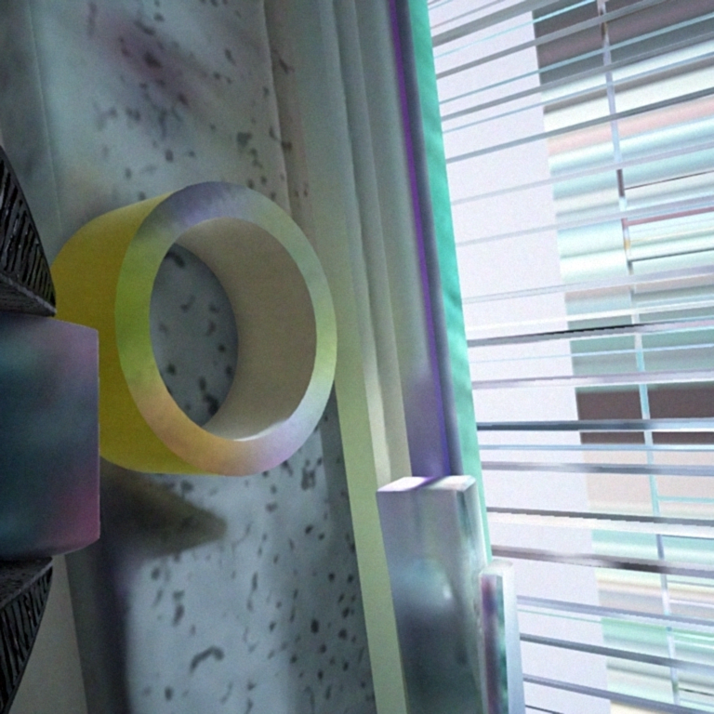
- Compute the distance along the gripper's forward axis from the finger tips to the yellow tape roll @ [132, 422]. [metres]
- Roughly 0.039 metres ahead of the tips.
